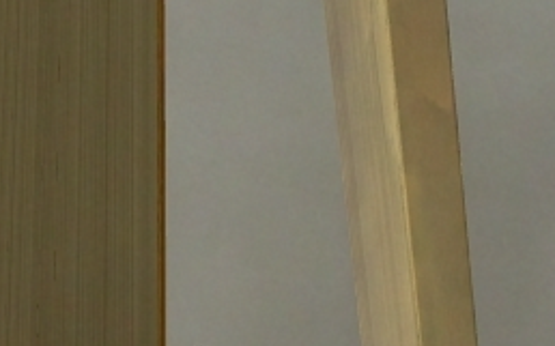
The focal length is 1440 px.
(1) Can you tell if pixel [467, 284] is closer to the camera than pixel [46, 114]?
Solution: nope
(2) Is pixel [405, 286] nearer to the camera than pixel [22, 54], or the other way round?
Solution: pixel [22, 54]
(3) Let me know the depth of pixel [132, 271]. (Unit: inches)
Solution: 3.3
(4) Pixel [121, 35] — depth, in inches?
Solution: 3.5
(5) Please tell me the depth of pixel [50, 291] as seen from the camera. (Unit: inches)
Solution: 3.3
